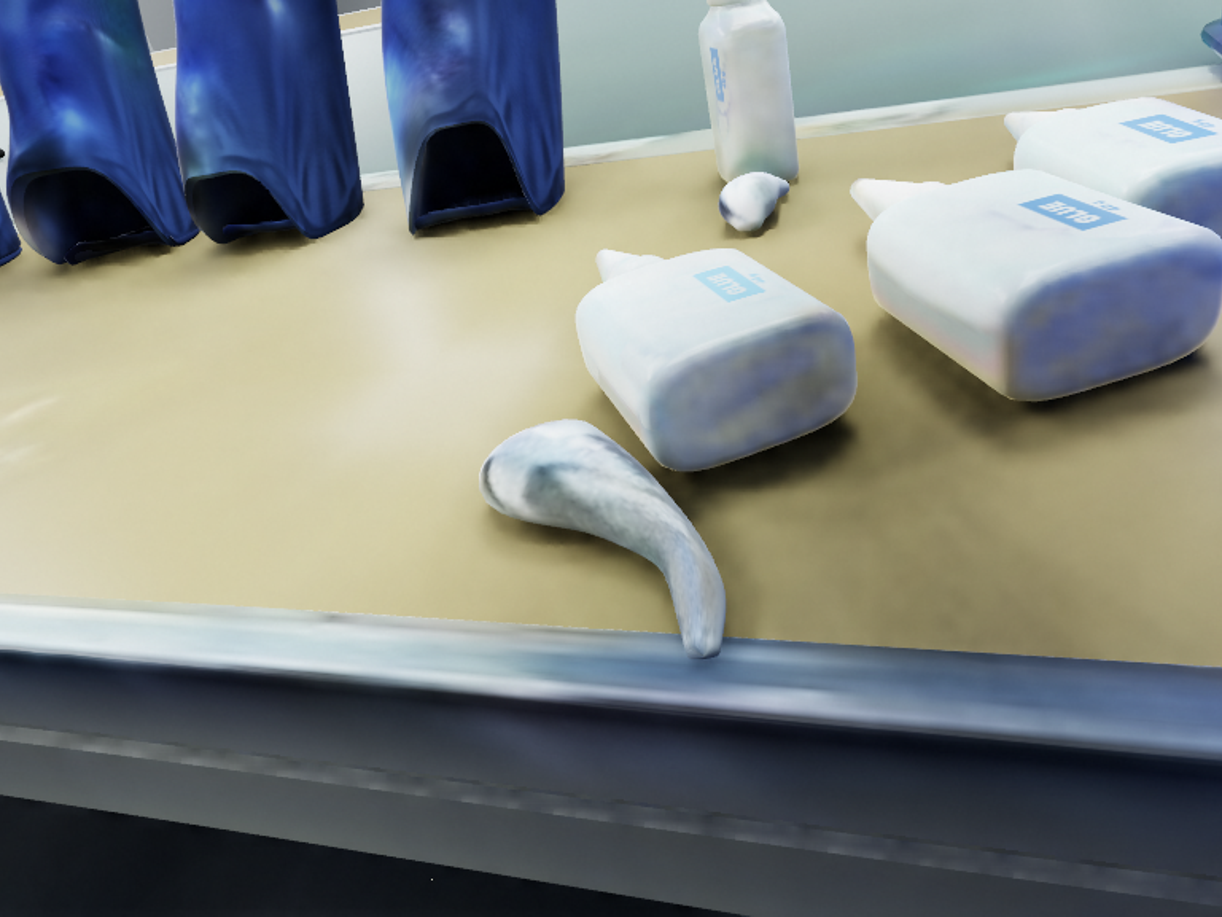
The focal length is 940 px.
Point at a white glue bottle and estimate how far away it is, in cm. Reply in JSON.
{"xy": [1076, 268], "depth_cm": 21.3}
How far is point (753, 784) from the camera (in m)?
0.174
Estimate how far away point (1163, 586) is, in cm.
17.4
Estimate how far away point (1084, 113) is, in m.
0.311
